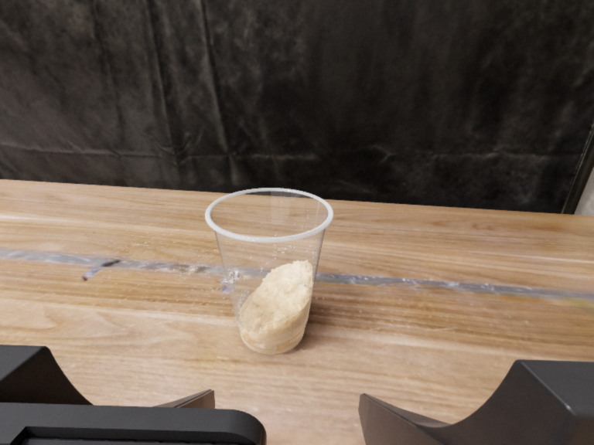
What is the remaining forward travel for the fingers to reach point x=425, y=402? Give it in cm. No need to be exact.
Close to 5 centimetres.
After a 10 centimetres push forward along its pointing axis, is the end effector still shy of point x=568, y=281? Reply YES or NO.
YES
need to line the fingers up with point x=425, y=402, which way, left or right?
From what I can see, right.
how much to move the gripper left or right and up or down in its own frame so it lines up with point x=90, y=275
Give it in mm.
It's 240 millimetres left and 31 millimetres down.
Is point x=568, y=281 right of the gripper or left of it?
Right!
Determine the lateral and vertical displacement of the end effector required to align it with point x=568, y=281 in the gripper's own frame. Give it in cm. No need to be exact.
Shift 34 centimetres right and 4 centimetres down.
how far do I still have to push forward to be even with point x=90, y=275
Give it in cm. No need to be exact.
Approximately 18 centimetres.
